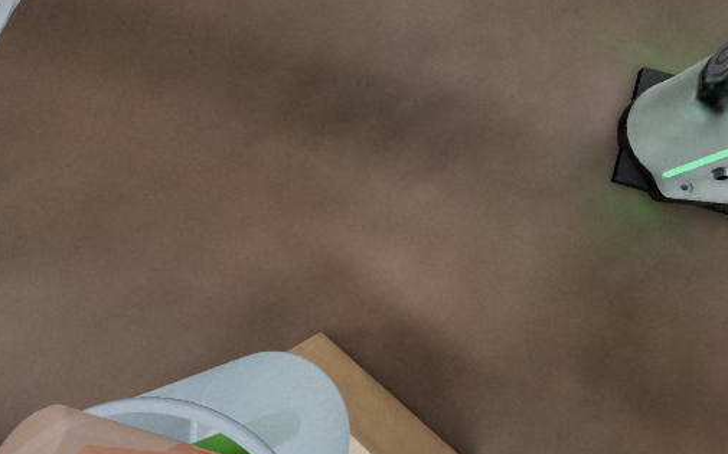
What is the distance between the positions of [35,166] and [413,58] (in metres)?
0.58

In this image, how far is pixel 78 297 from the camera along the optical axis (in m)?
0.43

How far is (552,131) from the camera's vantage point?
1.532ft

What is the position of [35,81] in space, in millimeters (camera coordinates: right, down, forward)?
(-503, -215, 514)

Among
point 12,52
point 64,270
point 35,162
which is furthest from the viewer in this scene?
point 12,52

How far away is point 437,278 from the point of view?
16.65 inches

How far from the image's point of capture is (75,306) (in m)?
0.43

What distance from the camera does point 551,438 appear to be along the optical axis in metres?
0.37

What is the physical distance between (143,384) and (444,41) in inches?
25.20

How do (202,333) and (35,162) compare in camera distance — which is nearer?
(202,333)

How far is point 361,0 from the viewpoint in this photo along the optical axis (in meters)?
0.53

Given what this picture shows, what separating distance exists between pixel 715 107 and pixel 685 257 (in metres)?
0.19

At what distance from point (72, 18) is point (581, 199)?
31.87 inches

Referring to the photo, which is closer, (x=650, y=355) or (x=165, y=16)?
(x=650, y=355)

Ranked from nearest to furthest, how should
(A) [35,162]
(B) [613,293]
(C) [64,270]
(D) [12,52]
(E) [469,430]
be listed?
(E) [469,430]
(B) [613,293]
(C) [64,270]
(A) [35,162]
(D) [12,52]

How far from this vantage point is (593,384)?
38.5cm

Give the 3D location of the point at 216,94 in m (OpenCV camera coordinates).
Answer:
(-0.219, -0.189, 0.499)

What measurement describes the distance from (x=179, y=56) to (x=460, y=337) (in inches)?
22.84

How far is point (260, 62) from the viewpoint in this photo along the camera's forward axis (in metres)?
0.51

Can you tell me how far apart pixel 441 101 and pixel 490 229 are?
0.20 m

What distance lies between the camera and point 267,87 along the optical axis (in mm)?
499

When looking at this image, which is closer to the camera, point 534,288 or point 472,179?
point 534,288

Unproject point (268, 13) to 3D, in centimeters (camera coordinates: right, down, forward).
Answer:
(-14.6, -31.7, 52.8)
